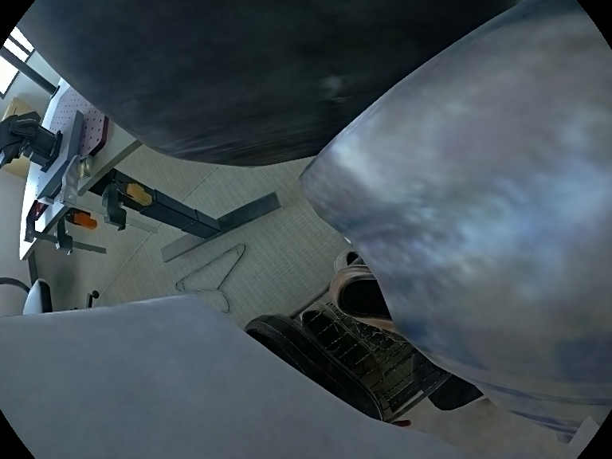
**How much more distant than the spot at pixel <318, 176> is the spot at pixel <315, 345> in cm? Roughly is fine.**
19

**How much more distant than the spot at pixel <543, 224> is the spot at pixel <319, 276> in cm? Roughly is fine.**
88

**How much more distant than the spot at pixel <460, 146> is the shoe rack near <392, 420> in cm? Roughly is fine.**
25

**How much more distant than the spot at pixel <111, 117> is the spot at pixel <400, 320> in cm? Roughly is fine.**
6

